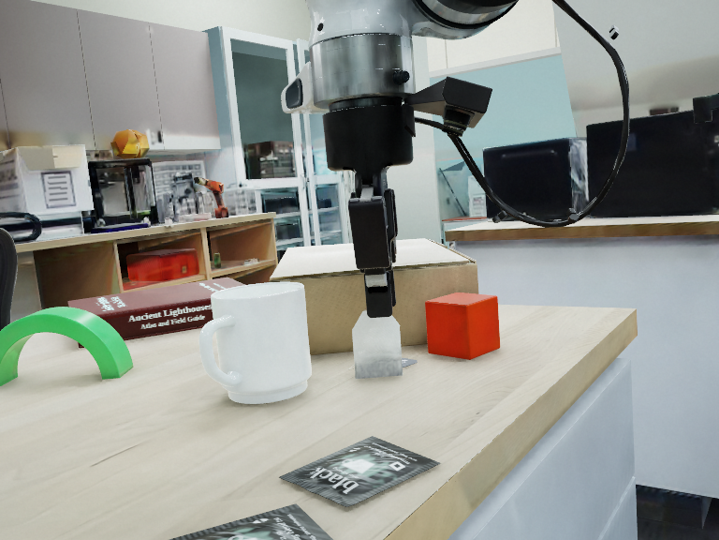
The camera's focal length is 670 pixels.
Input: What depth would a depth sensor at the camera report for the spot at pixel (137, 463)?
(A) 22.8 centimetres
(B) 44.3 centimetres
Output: (B) 44.3 centimetres
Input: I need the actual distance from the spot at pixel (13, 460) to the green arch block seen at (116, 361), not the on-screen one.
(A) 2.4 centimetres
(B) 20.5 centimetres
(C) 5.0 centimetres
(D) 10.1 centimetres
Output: (B) 20.5 centimetres
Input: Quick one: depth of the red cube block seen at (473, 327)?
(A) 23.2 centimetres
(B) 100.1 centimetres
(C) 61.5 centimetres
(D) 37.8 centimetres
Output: (C) 61.5 centimetres
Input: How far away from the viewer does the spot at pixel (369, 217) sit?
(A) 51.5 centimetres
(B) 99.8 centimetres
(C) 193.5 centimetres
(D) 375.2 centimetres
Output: (A) 51.5 centimetres
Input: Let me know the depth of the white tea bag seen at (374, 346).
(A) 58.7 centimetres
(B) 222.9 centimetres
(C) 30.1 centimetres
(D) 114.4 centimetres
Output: (A) 58.7 centimetres
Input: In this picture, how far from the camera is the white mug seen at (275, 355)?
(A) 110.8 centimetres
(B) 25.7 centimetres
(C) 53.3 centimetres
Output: (C) 53.3 centimetres
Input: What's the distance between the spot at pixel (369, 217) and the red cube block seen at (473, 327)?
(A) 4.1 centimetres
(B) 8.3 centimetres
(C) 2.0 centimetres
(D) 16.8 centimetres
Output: (D) 16.8 centimetres
